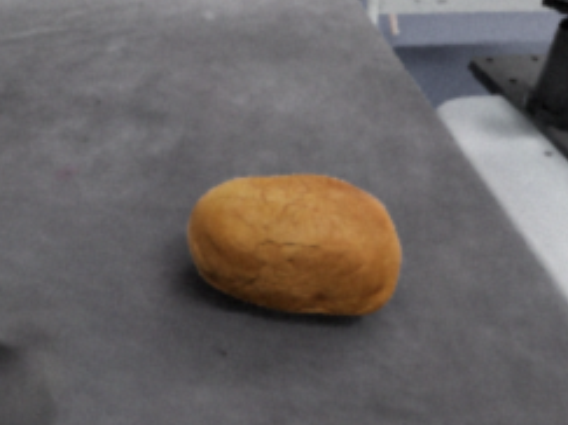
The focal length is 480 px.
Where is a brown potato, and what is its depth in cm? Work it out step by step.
Location: (246, 251)
Edge pixels: (189, 245), (399, 245)
Size in pixels = 399 − 189 = 210 px
True size ≈ 8.8 cm
Depth = focal length × true size ÷ size in pixels = 480 × 8.8 ÷ 210 = 20.1 cm
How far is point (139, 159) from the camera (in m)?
0.310
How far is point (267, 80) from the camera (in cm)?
39.9
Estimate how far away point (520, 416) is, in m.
0.179
